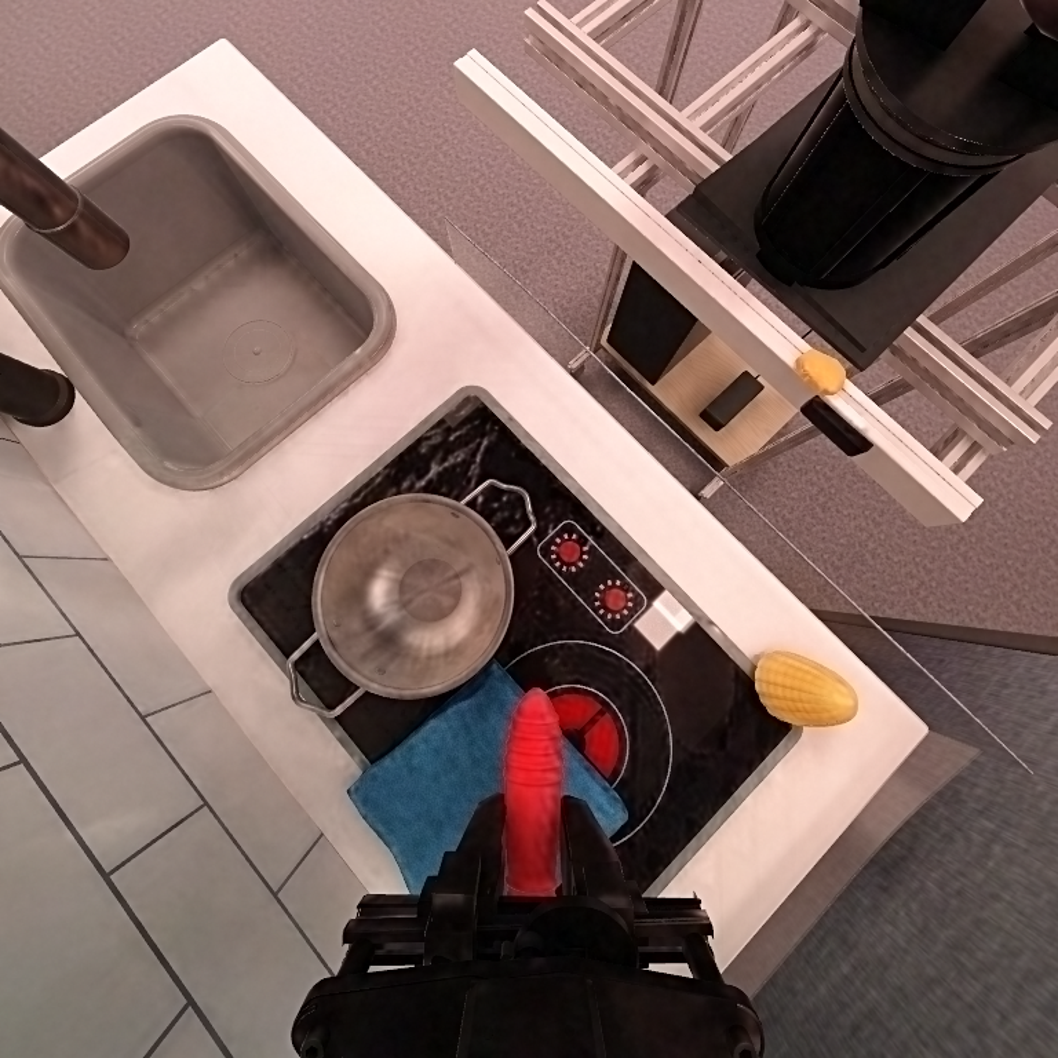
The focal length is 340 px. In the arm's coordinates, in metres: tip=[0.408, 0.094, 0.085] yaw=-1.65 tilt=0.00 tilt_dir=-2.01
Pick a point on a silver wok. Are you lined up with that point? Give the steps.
Silver wok: pixel (422, 573)
Where the gripper would land: (531, 768)
Gap right in the image: about -0.063 m
Gap up in the image: about 0.099 m
Image right, in the arm's axes = (cos(yaw), sin(yaw)) = (cos(-1.65), sin(-1.65)) = (-0.079, -0.997)
Image up, in the arm's axes = (-sin(yaw), cos(yaw)) = (0.997, -0.079)
Move = gap right * image right + gap up * image up = -0.063 * (-0.079, -0.997) + 0.099 * (0.997, -0.079) = (0.104, 0.055) m
Target = tip + move = (0.408, 0.094) + (0.104, 0.055) = (0.512, 0.149) m
Length of the move = sqrt(0.104^2 + 0.055^2) = 0.118 m
Lined up (within 0.02 m)? 0.118 >= 0.02, so no
